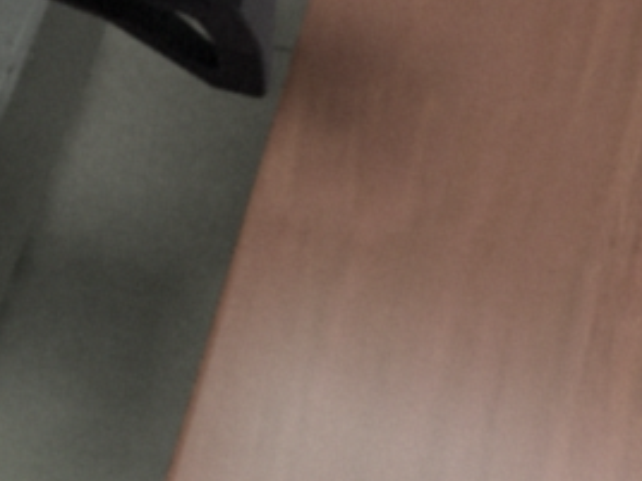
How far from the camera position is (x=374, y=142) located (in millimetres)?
373

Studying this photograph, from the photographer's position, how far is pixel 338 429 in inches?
13.71

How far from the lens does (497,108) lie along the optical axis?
1.245ft

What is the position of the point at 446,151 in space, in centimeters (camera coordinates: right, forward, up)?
(4.2, 37.4, 2.9)

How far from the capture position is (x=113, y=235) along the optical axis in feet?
3.667

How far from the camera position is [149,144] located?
1.144 meters

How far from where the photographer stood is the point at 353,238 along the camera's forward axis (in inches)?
14.35

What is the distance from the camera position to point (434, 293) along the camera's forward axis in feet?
1.187

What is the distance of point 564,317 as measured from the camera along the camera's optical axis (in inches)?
14.27

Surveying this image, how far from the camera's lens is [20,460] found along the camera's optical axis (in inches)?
41.58
